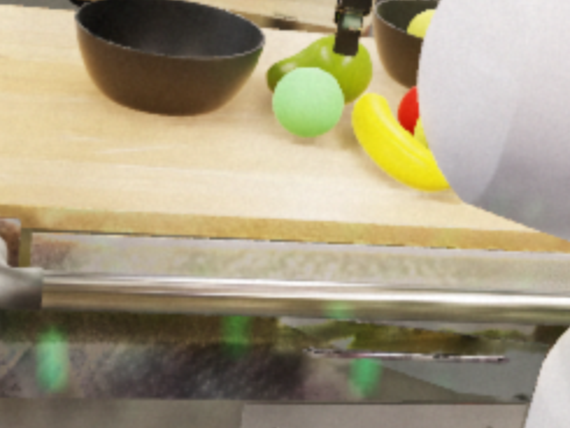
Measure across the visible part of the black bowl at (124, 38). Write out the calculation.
Real span ≈ 15.2 cm
Edge pixels: (82, 55), (259, 55)
Span in the image = 259 − 82 = 177 px
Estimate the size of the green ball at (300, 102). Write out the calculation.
Real span ≈ 6.0 cm
Edge pixels: (272, 102), (343, 102)
Span in the image = 343 − 272 = 71 px
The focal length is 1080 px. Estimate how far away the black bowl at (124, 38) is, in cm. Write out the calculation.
Depth = focal length × real span / span in the image = 1080 × 15.2 / 177 = 92.7 cm
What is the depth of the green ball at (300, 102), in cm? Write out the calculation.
Depth = focal length × real span / span in the image = 1080 × 6.0 / 71 = 91.3 cm
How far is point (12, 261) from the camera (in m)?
0.757
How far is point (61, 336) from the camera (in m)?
0.772
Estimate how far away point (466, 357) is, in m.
0.835
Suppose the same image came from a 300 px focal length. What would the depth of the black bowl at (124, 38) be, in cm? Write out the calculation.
Depth = focal length × real span / span in the image = 300 × 15.2 / 177 = 25.8 cm
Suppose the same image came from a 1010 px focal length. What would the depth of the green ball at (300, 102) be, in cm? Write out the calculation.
Depth = focal length × real span / span in the image = 1010 × 6.0 / 71 = 85.4 cm
